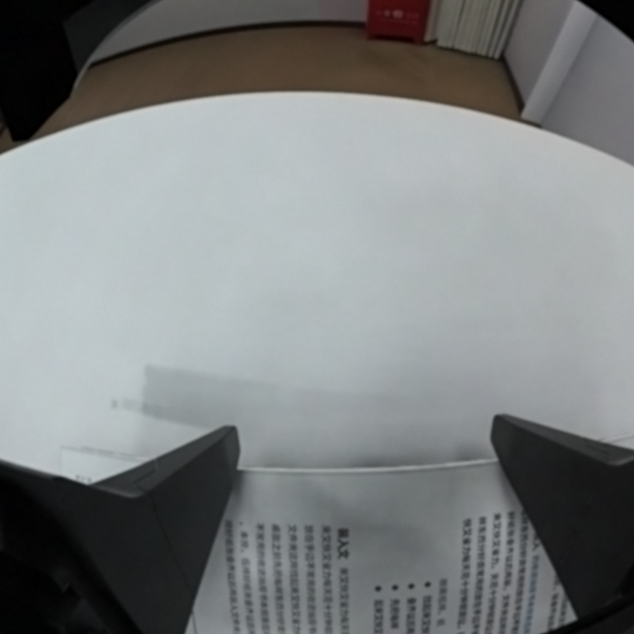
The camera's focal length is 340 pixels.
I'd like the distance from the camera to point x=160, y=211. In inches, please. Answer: The distance from the camera to point x=160, y=211 comes out to 8.2 in.
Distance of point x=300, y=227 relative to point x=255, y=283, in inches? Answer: From point x=255, y=283 to point x=300, y=227 it is 1.7 in.
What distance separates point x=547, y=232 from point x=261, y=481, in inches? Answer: The estimated distance from point x=261, y=481 to point x=547, y=232 is 8.6 in.
